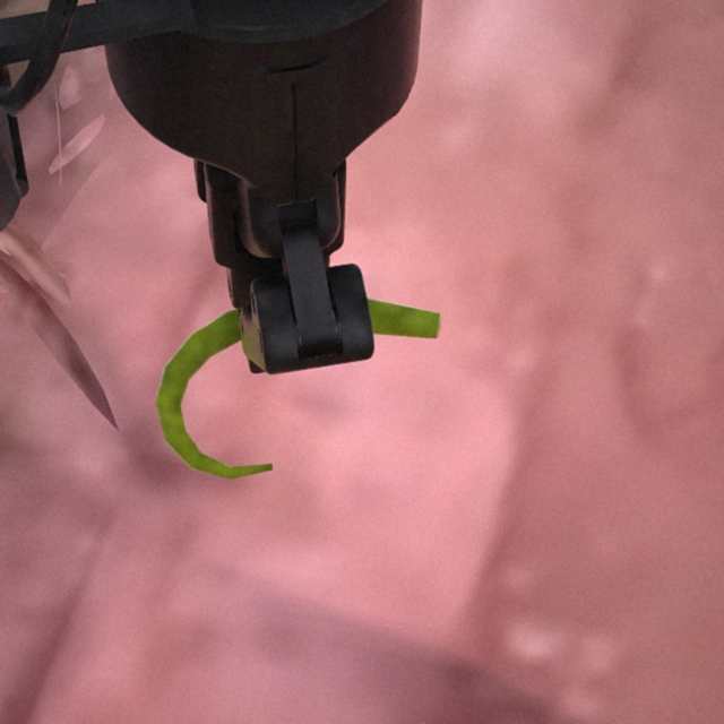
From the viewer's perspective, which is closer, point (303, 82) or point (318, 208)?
point (303, 82)

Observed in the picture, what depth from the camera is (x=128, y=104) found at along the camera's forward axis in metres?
0.396

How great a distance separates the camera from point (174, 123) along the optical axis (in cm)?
38.5

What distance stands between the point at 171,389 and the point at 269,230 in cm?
11.1

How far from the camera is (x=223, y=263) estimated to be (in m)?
0.453

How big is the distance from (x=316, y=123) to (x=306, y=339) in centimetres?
5.7

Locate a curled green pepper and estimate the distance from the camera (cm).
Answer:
[199, 351], 50.9 cm

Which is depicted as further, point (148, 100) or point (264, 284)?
point (264, 284)

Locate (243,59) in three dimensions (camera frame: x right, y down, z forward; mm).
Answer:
(-25, -64, 360)

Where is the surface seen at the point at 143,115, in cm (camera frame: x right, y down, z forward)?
(-5.0, -5.6, 39.2)

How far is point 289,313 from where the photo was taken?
0.413 metres

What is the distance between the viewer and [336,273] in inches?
16.47

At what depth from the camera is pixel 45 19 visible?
0.989ft

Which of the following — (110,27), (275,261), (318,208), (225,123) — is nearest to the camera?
(110,27)

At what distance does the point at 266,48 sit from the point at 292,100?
17mm

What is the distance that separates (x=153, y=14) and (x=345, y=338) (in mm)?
100

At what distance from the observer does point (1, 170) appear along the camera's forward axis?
0.347 meters

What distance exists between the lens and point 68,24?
302 mm
